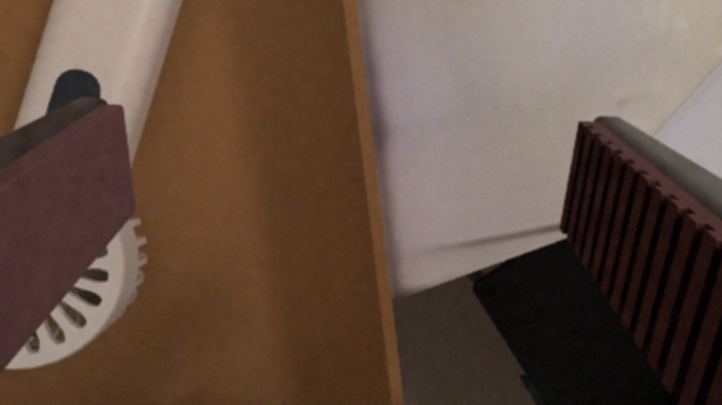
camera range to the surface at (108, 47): 7 inches
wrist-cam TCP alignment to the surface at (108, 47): left: 3 inches; up: 0 inches
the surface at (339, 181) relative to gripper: left: 0 inches; down: 2 inches; forward: 4 inches
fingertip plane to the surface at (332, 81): 4 inches
